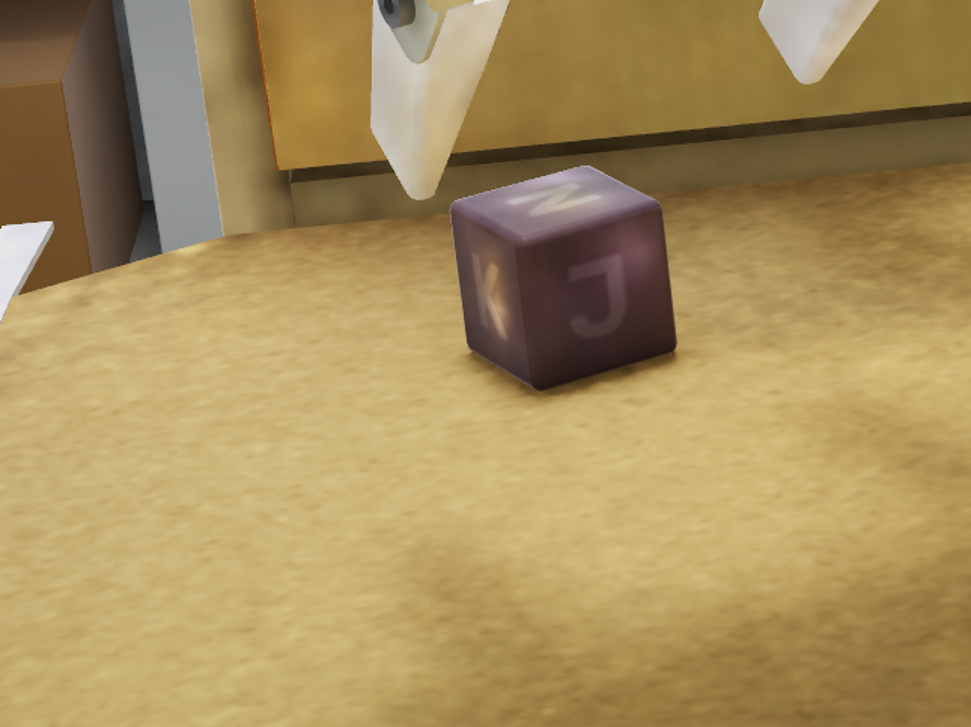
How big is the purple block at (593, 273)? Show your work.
Actual size ~ 4.2 cm
Opposite edges: (460, 291), (668, 264)
Size in the image = sqrt((668 - 460)**2 + (291 - 264)**2) = 210 px
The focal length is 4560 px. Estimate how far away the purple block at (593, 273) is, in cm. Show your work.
Depth = focal length * actual size / size in the image = 4560 * 4.2 / 210 = 91.2 cm
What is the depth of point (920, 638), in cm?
75.0
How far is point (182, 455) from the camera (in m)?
0.858
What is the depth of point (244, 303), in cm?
93.4
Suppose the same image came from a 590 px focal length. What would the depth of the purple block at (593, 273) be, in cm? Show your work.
Depth = focal length * actual size / size in the image = 590 * 4.2 / 210 = 11.8 cm
